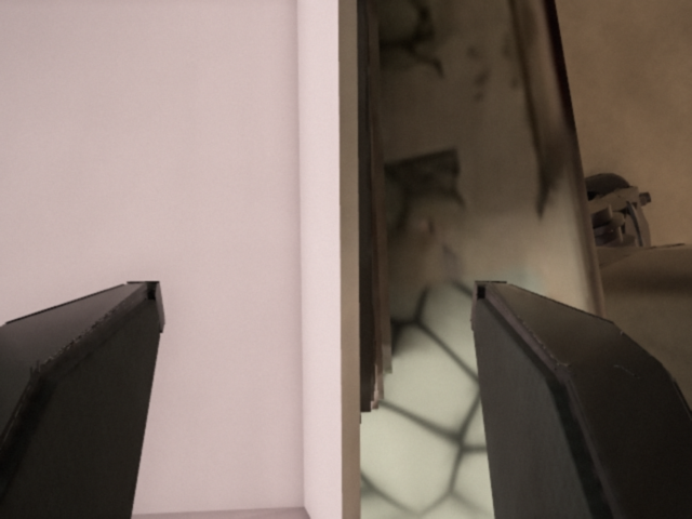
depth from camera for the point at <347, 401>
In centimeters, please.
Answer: 11.4 cm
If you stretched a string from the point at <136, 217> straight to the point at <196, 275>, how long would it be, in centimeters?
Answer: 1.2 cm
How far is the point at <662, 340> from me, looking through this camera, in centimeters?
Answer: 33.9 cm
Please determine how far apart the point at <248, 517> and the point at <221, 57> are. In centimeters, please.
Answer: 6.8 cm
